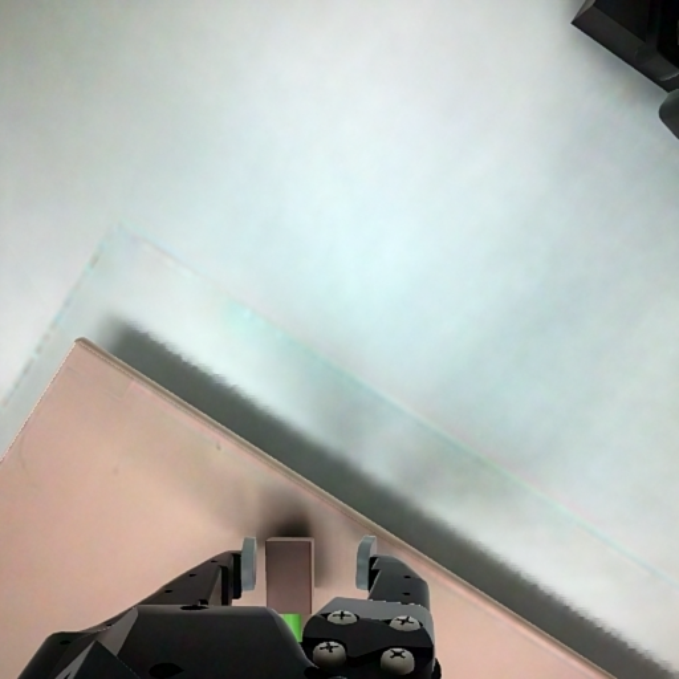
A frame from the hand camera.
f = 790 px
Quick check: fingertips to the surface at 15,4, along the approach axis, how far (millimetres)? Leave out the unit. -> 23
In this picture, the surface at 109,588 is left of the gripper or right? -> left
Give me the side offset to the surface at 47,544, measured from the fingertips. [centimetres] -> left 7.1
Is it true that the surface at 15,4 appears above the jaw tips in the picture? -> yes
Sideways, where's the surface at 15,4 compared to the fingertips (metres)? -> left 0.078
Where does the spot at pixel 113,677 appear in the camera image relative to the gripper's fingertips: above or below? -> below
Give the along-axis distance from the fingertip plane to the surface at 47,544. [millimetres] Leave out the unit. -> 8
